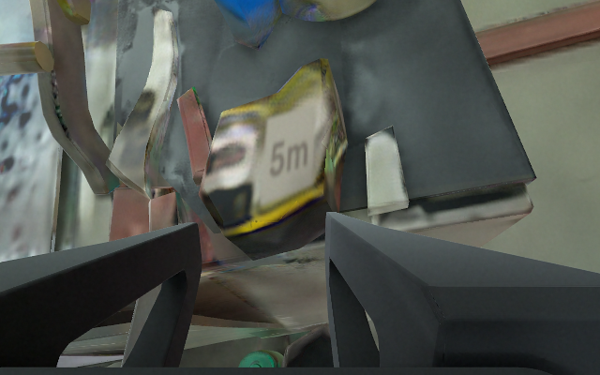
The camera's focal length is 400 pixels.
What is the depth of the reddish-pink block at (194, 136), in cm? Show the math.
Actual size ≈ 1.3 cm
Opposite edges: (186, 138), (209, 133)
Size in pixels = √((209 − 186)² + (138 − 133)²) = 24 px
Distance from the camera = focal length × actual size ÷ size in pixels = 400 × 1.3 ÷ 24 = 21.7 cm
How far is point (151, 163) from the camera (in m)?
0.217
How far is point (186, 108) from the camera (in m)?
0.223
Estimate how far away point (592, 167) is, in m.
1.029
